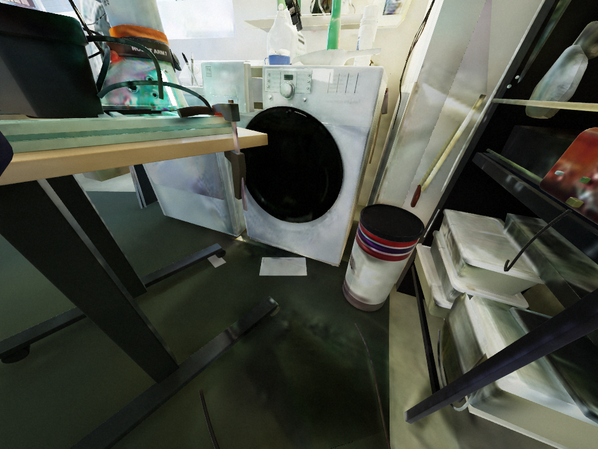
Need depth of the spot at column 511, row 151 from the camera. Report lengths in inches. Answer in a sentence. The depth is 22 inches.
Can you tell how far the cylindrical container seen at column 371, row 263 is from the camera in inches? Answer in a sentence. The depth is 33 inches.
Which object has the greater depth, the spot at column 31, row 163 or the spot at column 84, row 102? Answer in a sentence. The spot at column 84, row 102 is the more distant one.
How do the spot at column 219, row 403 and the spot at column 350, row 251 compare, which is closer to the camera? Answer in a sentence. The spot at column 219, row 403 is closer.
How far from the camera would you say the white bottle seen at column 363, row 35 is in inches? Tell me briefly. Roughly 33 inches.
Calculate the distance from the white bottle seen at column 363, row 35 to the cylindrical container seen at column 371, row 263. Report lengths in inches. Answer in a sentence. They're about 39 inches apart.
